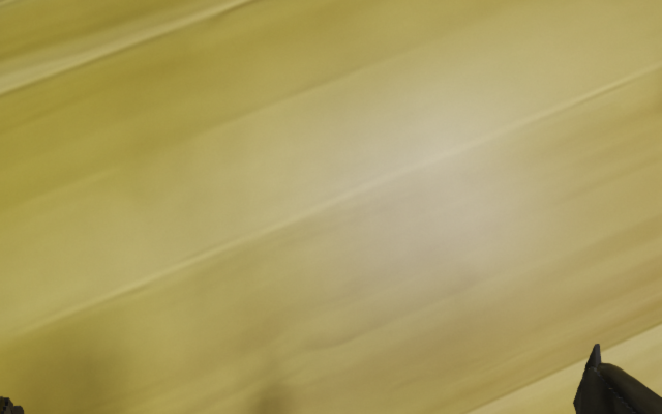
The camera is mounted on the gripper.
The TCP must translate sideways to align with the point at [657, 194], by 8.2 inches to the right.
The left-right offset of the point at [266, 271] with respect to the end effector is 0.9 inches to the left.
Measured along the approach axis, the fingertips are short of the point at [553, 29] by 11.5 inches.
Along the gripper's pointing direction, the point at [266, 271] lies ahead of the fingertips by 7.9 inches.
